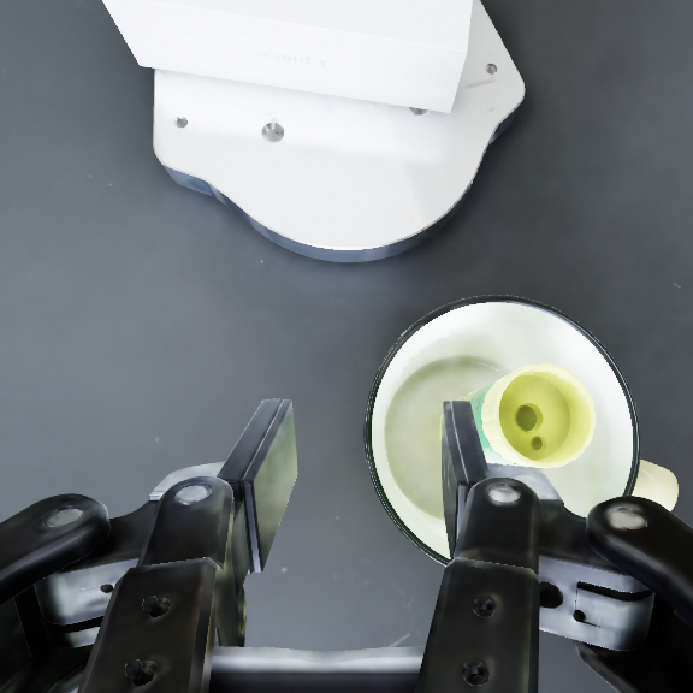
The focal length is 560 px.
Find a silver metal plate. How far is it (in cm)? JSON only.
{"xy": [326, 176], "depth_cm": 27.4}
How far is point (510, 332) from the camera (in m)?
0.221
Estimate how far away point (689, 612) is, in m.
0.073
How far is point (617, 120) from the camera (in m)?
0.316
